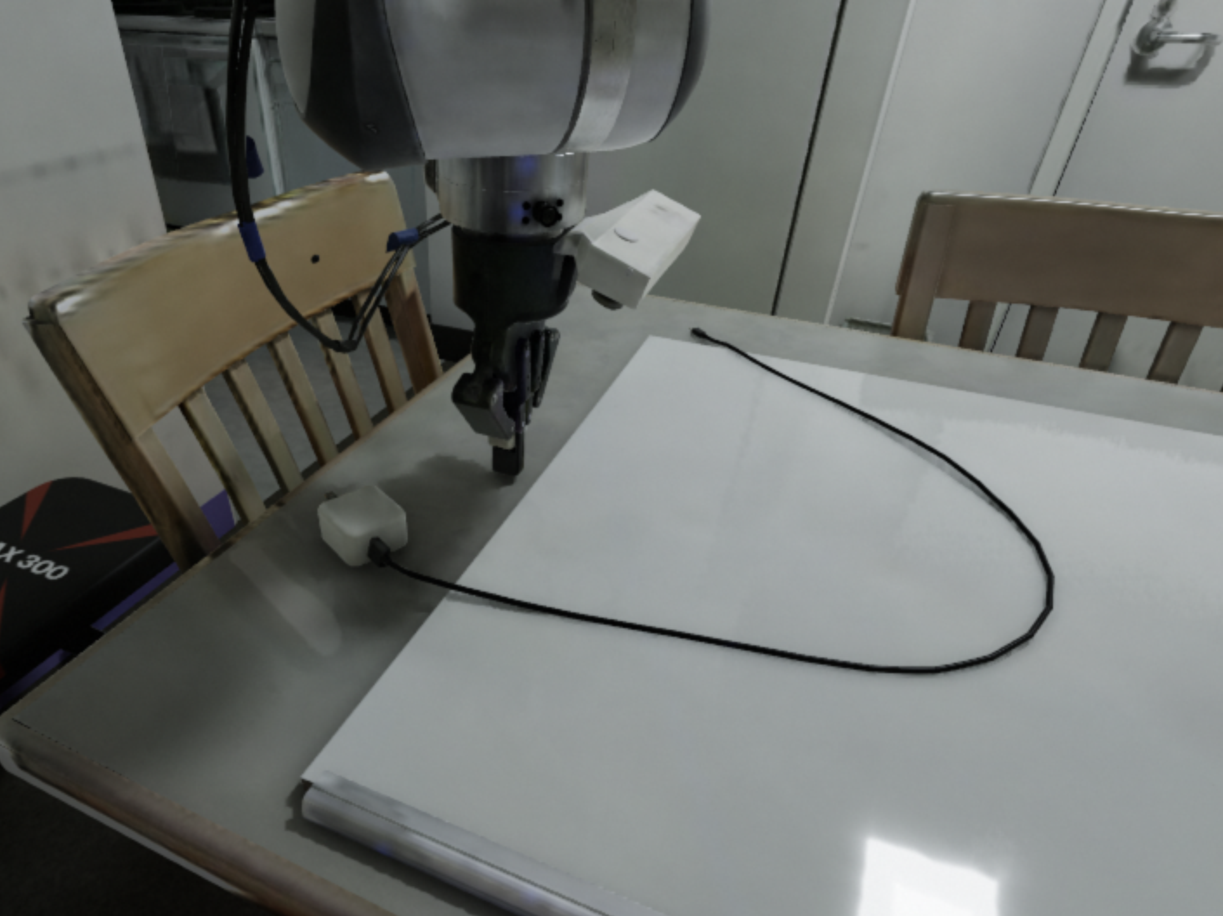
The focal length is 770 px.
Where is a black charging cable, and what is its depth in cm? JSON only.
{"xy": [670, 632], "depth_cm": 43.2}
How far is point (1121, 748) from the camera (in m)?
0.376
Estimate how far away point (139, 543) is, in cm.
105.5
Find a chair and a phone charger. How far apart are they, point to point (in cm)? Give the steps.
Chair: pixel (176, 306), depth: about 57.1 cm
Phone charger: pixel (361, 507), depth: about 49.3 cm
Difference in the image plane: about 21.5 cm
Depth difference = 57.1 - 49.3 = 7.8 cm
Total distance = sqrt(difference in the image plane^2 + depth difference^2) = sqrt(21.5^2 + 7.8^2) = 22.9 cm
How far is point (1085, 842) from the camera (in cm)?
33.4
